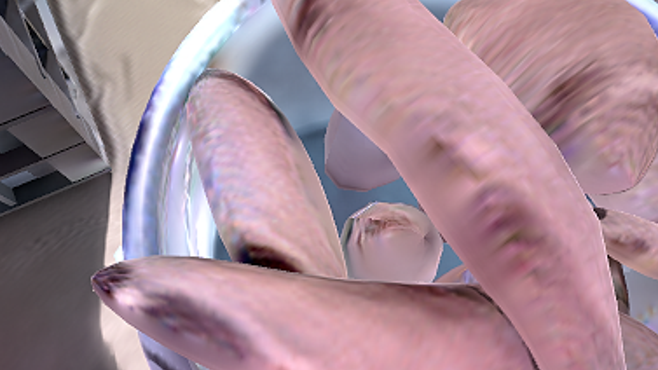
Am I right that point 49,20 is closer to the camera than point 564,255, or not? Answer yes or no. No
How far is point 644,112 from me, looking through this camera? Seen from the camera, point 644,112 lies at a depth of 5.6 in.
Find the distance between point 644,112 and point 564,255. A straight line from point 644,112 to point 564,255 would be 1.4 in long.
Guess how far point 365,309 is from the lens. Point 365,309 sits 5.8 in from the camera.
